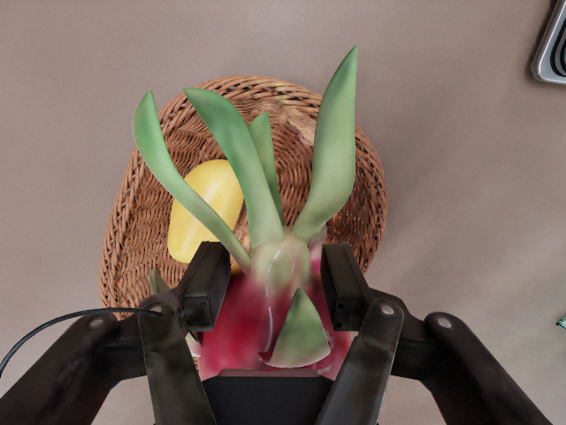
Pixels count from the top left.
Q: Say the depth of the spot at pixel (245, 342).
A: 13.0 centimetres
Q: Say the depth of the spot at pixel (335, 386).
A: 6.9 centimetres
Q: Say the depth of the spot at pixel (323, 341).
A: 10.5 centimetres
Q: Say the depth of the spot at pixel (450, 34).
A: 25.1 centimetres
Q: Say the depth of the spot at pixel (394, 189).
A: 30.6 centimetres
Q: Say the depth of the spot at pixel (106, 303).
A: 27.5 centimetres
